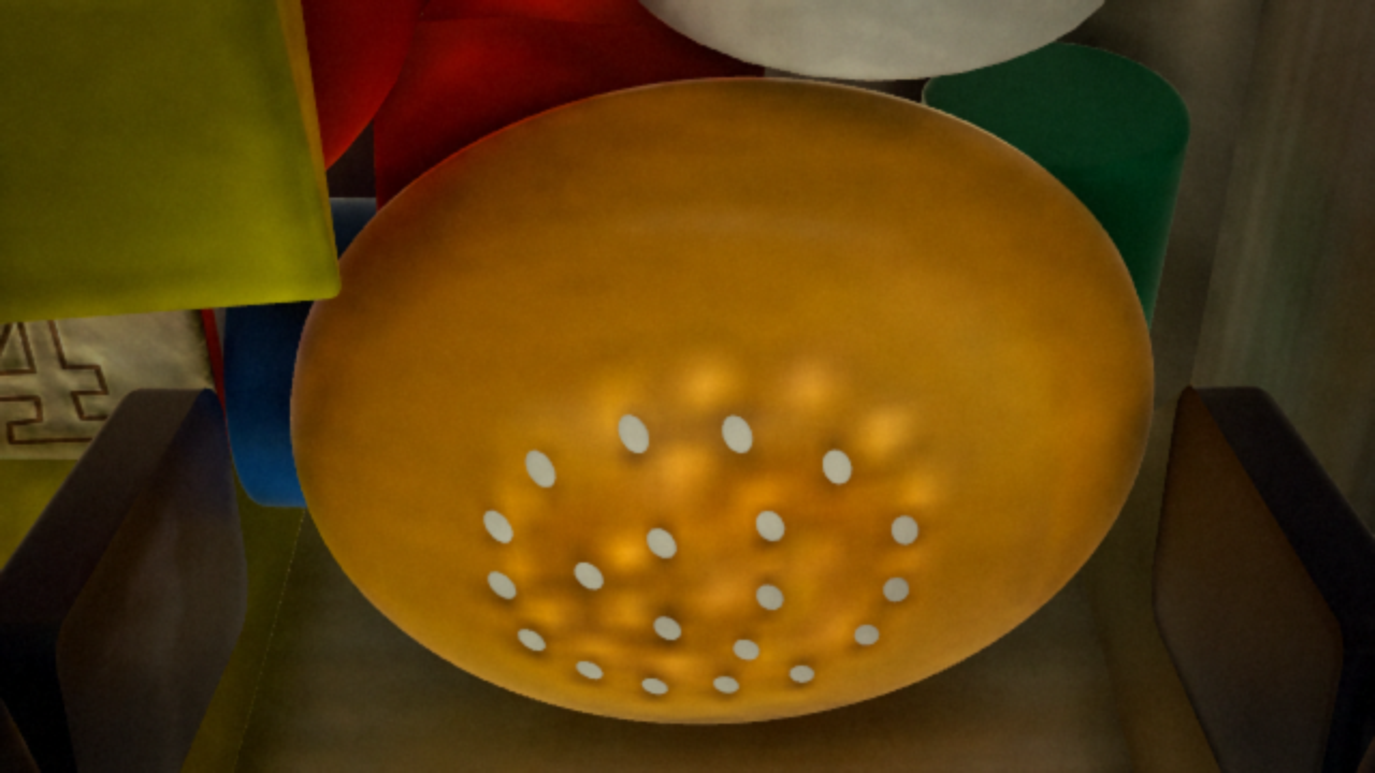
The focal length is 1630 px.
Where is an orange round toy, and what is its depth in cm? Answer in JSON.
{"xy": [727, 361], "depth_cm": 11.2}
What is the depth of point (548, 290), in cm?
11.1
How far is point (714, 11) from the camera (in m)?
0.11
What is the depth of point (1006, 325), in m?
0.12
